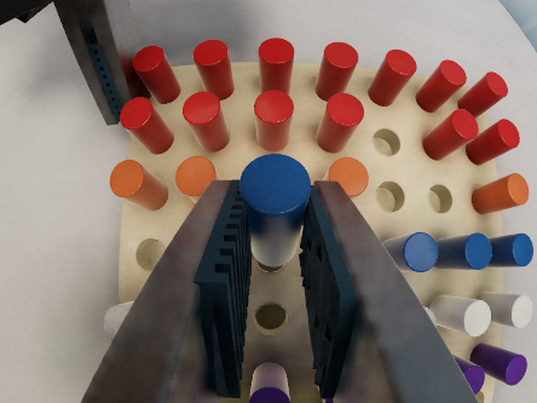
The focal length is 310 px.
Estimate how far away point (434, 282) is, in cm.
13.0
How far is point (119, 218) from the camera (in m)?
0.144
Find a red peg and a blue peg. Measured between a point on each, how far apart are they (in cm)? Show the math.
Red peg: pixel (397, 59), depth ≈ 11.0 cm
Blue peg: pixel (273, 206), depth ≈ 5.9 cm
Difference in the image plane ≈ 8.4 cm
Depth difference = 11.0 − 5.9 = 5.1 cm
Total distance = √(difference in the image plane² + depth difference²) = √(8.4² + 5.1²) = 9.8 cm
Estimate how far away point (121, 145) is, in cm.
14.7
